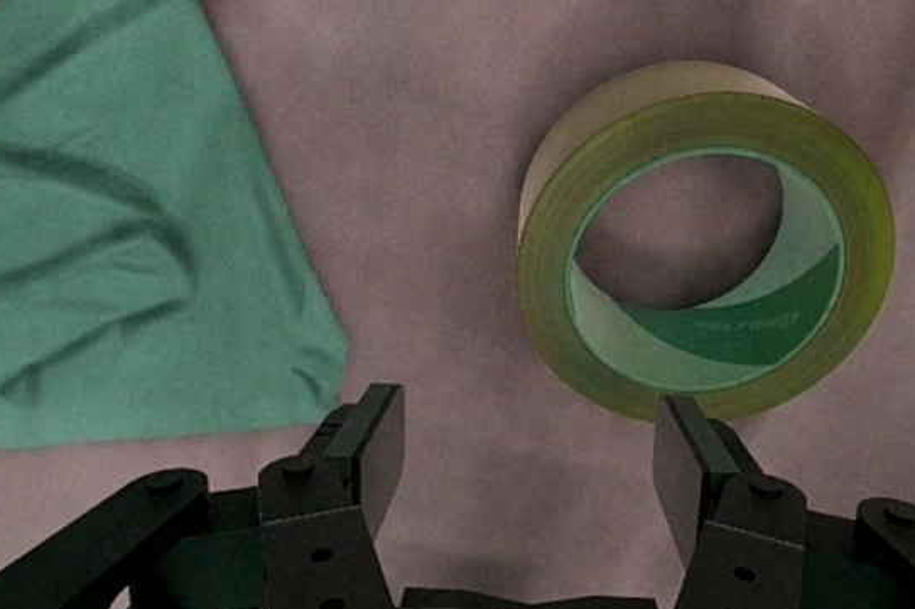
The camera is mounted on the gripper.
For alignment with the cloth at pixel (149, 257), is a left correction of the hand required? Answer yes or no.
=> Yes.
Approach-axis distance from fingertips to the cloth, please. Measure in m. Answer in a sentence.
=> For the fingertips to be even with the cloth, the arm must advance 0.086m.
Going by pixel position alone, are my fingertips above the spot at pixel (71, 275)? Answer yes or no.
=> No.
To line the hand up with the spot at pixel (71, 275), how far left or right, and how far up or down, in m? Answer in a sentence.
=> The gripper is lined up with the spot at pixel (71, 275) once it moves 0.158m left and 0.017m up.
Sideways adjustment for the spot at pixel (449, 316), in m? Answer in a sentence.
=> The left/right gap between the gripper fingers and the spot at pixel (449, 316) measures 0.031m left.
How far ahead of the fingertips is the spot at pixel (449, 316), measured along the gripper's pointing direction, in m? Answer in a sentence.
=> Measured along the approach axis, the fingertips are short of the spot at pixel (449, 316) by 0.108m.
